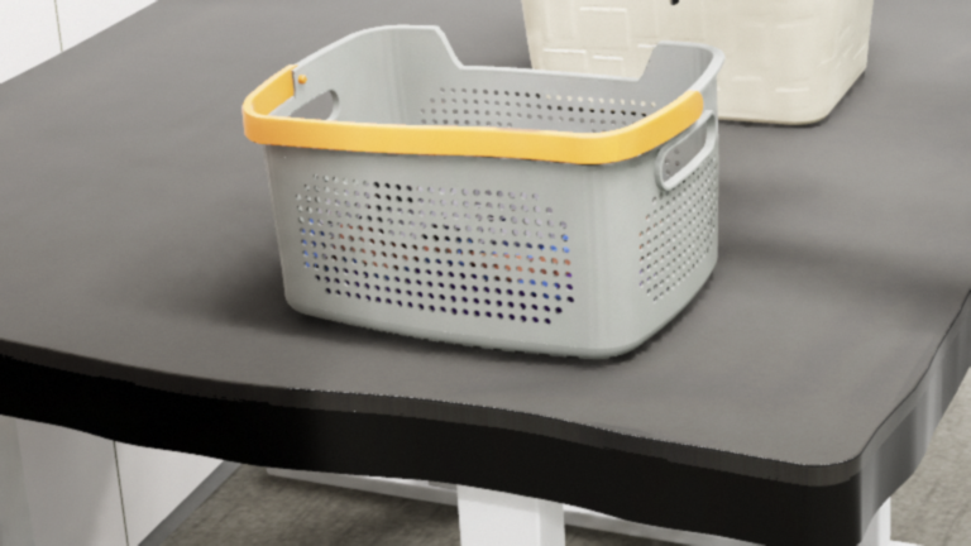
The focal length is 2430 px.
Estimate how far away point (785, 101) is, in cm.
244.2
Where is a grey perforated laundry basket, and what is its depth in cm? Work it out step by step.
Location: (377, 120)
Edges: (266, 176), (717, 205)
Span in pixels = sqrt((717 - 266)**2 + (205 - 176)**2) = 452 px
Real span ~ 37.9 cm
Distance = focal length * real span / span in pixels = 2430 * 37.9 / 452 = 203.8 cm
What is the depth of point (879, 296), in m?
2.06
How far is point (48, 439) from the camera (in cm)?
300.8
